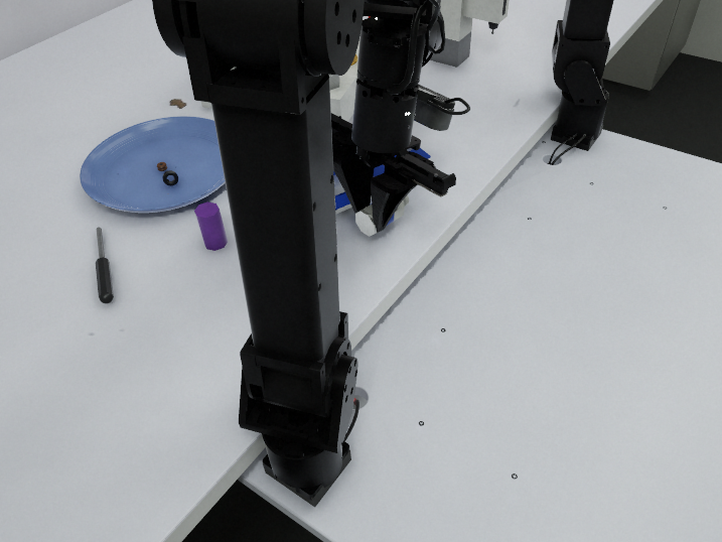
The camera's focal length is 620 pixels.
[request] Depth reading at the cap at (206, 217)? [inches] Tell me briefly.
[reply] Looks like 25.0 in.
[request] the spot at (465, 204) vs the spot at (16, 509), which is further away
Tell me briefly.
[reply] That's the spot at (465, 204).
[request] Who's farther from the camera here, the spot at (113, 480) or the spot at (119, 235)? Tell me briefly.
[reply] Probably the spot at (119, 235).
